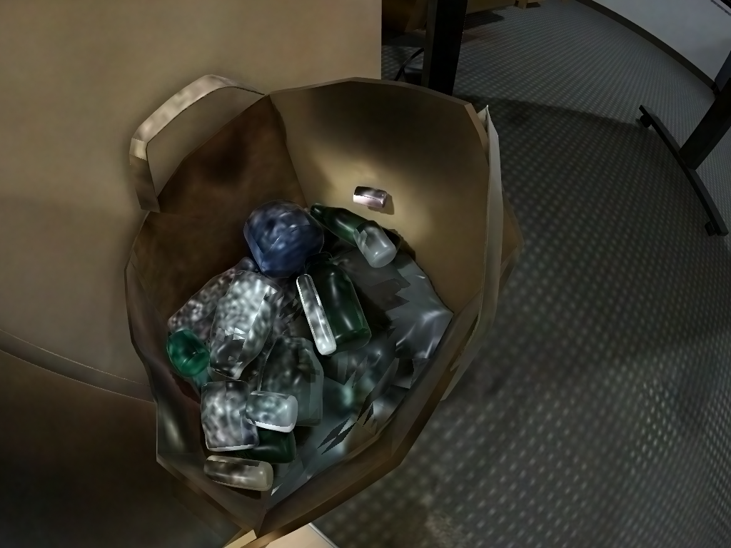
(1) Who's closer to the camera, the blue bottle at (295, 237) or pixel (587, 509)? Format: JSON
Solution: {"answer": "blue bottle at (295, 237)"}
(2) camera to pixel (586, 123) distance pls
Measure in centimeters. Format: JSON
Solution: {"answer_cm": 82}
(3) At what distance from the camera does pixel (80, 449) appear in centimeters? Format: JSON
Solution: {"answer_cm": 15}
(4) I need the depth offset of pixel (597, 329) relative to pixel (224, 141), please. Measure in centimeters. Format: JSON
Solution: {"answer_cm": 31}
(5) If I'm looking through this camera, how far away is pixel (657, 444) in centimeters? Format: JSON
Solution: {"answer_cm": 40}
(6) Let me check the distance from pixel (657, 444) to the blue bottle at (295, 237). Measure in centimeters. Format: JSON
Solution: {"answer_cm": 77}
